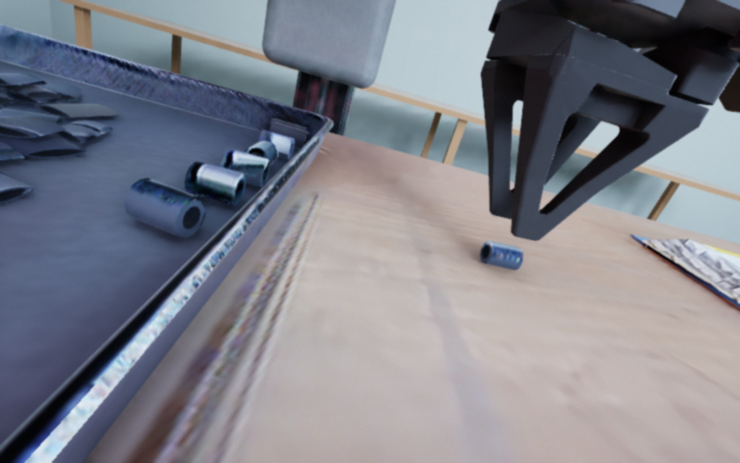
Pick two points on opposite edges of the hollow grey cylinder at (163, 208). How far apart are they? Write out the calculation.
True span ≈ 1.6 cm
Opposite edges: (156, 227), (173, 187)
Apparent span = √((173 − 156)² + (227 − 187)²) = 43 px
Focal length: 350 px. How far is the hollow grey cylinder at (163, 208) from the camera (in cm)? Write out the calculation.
Distance = focal length × true span ÷ apparent span = 350 × 1.6 ÷ 43 = 13.0 cm
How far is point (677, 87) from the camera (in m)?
0.13
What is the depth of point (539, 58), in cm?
13.0
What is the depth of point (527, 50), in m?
0.14
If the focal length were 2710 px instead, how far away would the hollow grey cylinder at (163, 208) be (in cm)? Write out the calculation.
Distance = focal length × true span ÷ apparent span = 2710 × 1.6 ÷ 43 = 100.8 cm
